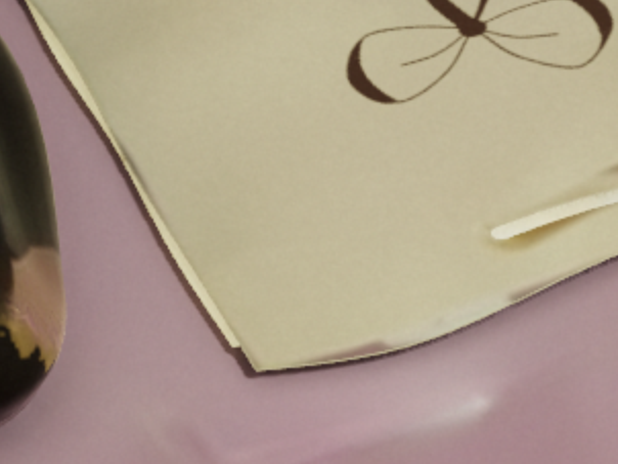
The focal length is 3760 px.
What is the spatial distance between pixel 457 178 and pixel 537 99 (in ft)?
0.155

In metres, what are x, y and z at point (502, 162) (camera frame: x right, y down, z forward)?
(0.060, -0.022, 1.169)

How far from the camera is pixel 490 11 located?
1228mm

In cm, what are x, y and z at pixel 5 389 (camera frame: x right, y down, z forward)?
(-8.5, 4.4, 105.8)

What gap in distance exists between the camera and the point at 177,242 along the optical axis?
45.00 inches

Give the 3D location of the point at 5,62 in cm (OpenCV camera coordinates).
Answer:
(-9.3, -5.2, 115.6)

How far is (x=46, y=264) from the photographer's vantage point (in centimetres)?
108.9

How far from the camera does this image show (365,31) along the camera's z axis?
1.221 meters

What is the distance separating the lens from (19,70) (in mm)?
1162

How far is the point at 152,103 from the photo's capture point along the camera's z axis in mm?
1195

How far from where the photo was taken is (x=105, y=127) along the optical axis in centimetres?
118.8

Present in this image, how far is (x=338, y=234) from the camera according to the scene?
1144 mm

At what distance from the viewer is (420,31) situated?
4.004 feet
